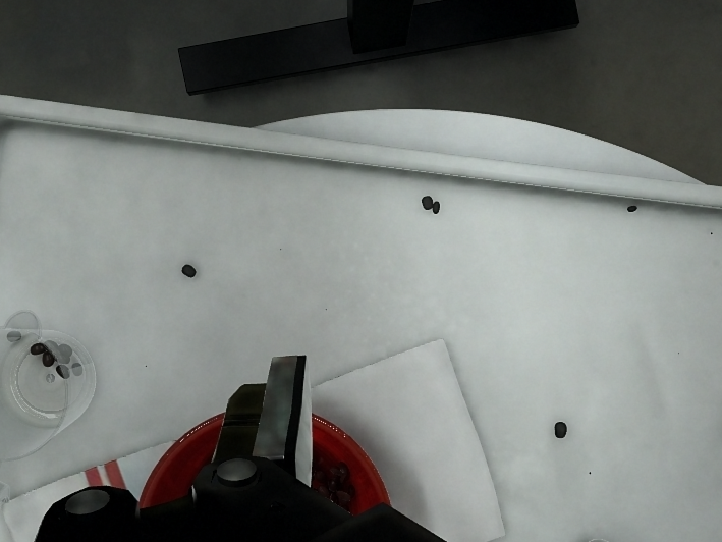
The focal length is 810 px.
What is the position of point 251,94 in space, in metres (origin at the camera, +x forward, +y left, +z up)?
(1.308, 0.177, 0.285)

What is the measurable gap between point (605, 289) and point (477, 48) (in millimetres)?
823

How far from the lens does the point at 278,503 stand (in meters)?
0.104

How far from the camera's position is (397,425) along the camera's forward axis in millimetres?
569

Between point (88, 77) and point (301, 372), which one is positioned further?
point (88, 77)

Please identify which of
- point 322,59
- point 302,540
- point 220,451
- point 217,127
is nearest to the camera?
point 302,540

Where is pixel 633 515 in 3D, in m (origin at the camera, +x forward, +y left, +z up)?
(0.573, -0.191, -0.171)

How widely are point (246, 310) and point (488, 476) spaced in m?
0.205

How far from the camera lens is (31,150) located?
575 millimetres

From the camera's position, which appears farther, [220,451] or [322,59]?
[322,59]

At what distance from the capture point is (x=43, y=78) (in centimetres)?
130.7

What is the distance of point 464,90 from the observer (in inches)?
51.52

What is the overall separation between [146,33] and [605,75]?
0.743 meters

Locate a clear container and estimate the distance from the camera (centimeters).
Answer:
(23, 399), 57.0 centimeters

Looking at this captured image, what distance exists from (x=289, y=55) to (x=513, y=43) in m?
0.363

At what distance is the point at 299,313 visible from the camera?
57.4 cm

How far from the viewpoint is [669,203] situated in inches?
22.47

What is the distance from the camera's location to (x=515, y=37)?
125.9 centimetres
